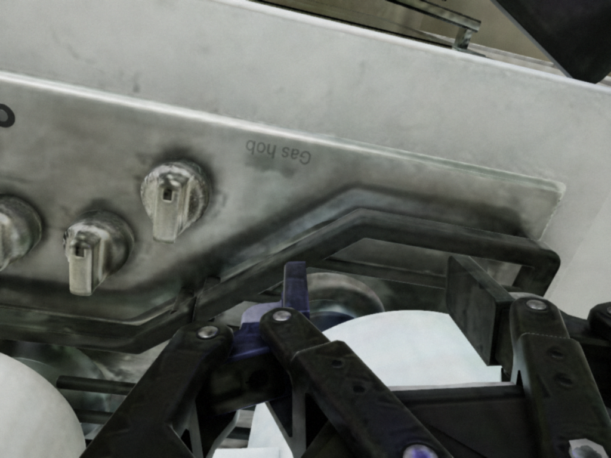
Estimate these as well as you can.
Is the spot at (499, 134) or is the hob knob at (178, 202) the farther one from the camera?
The spot at (499, 134).
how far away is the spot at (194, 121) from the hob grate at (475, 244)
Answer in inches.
Around 7.9 in.
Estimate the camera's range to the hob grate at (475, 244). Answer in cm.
Around 31.2 cm.
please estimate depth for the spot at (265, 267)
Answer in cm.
Around 31.6 cm.
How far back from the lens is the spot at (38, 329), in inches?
Around 12.8 in.
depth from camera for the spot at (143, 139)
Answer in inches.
Around 12.0 in.
